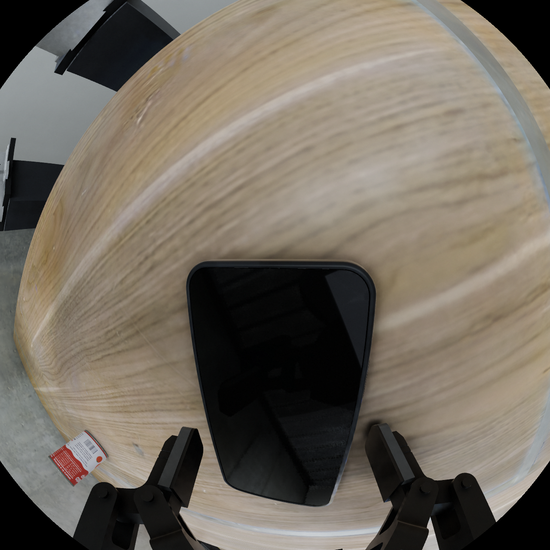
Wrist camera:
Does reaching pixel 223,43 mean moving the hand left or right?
left
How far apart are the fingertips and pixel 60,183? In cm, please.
27.9
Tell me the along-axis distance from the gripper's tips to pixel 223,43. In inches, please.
1.0
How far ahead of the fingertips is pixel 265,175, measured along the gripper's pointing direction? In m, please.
0.017
